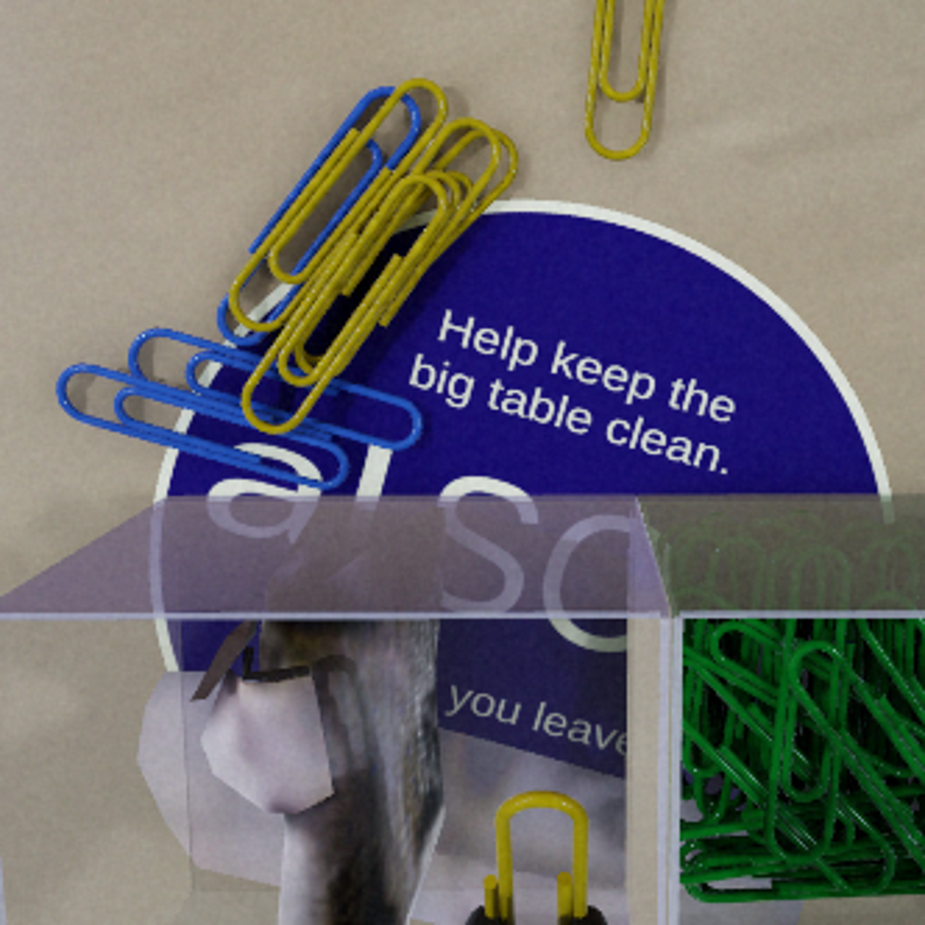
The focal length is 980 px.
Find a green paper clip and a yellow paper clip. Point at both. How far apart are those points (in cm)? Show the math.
Green paper clip: pixel (784, 695), depth: about 15.1 cm
Yellow paper clip: pixel (572, 901), depth: about 10.6 cm
Gap in the image plane: about 3.4 cm
Depth gap = 15.1 - 10.6 = 4.5 cm
Total distance = sqrt(gap in the image plane^2 + depth gap^2) = sqrt(3.4^2 + 4.5^2) = 5.6 cm
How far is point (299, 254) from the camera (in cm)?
16.4
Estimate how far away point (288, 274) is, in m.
0.16
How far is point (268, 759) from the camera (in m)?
0.12
